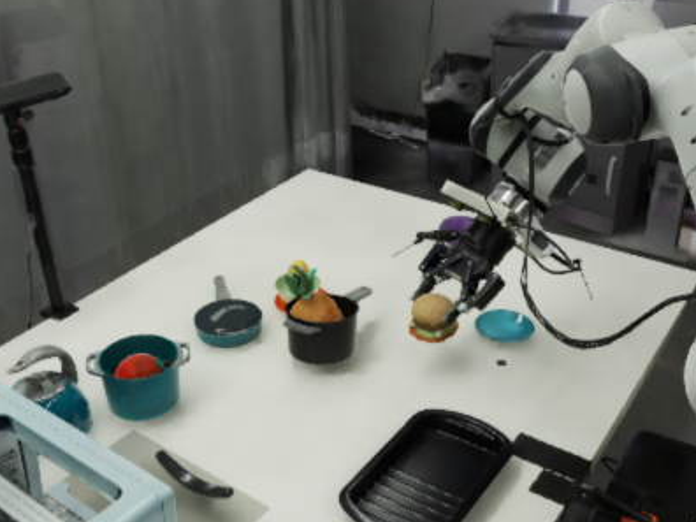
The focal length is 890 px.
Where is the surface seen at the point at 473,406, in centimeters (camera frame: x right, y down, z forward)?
(18.8, 21.7, 132.8)

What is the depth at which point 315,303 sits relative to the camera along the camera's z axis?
1.388m

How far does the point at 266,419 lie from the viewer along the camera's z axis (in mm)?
1306

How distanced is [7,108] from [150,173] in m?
1.091

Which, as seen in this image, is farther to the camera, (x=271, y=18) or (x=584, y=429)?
(x=271, y=18)

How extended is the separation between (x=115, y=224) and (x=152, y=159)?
0.205 meters

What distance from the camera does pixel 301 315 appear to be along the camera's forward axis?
1.385m

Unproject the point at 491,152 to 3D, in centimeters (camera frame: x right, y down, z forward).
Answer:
(21.2, -16.1, 130.9)

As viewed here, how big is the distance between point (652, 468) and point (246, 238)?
3.012 ft

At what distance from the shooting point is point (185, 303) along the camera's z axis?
1.585 meters

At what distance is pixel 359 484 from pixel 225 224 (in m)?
0.837

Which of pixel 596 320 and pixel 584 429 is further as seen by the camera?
pixel 596 320

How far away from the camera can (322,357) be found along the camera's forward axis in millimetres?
1378

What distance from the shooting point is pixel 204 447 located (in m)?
1.254

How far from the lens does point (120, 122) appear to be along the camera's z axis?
2.320 metres

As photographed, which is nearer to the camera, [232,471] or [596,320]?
[232,471]

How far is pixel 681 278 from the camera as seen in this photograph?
165.1cm
